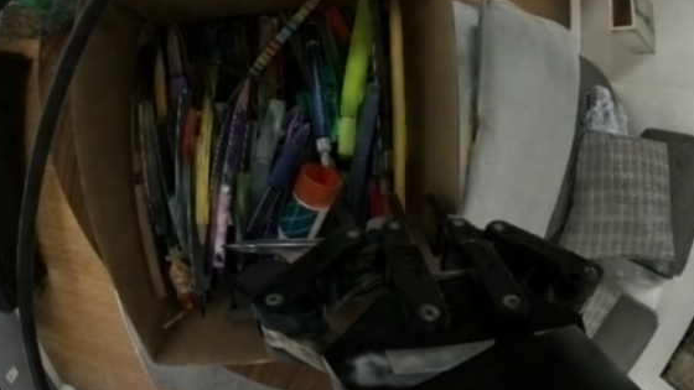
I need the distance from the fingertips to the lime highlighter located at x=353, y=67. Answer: 95 millimeters
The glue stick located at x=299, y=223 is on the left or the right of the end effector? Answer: Left
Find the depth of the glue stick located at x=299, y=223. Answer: 181 millimeters
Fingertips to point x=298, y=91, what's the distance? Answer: 113 millimeters
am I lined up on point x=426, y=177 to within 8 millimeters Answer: No
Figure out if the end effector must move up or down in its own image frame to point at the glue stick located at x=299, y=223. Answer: Down
